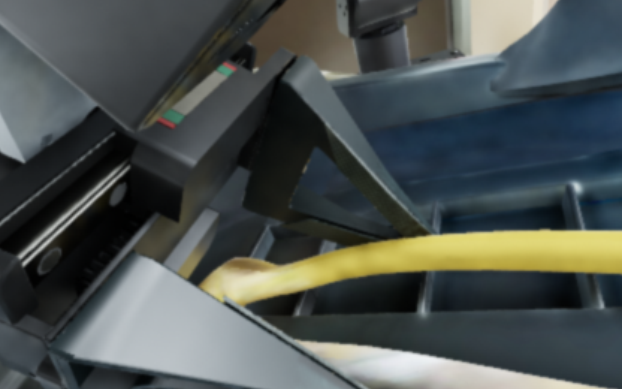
Depth order question: does the point at (239, 100) come after the point at (150, 57) going away from the camera? (yes/no)
yes
If I'm looking through this camera, how far away is the point at (74, 154) in centimetres? Reply in plain English.
Roughly 8.5 cm from the viewpoint.
Find the depth of the point at (456, 123). Answer in centimetres. Reply in plain English.
18.7 cm.
If you stretched a string from the point at (235, 214) straight to the point at (74, 154), how long would it be in centimetres? Reply in plain English.
About 15.9 cm.
Estimate the camera's range to the point at (235, 214). Answer in centimetres. Reply in plain English.
Close to 24.2 cm.
Could you check which is nearer to the camera, the point at (588, 316) or the point at (326, 186)? Reply in plain English.
Should be the point at (588, 316).
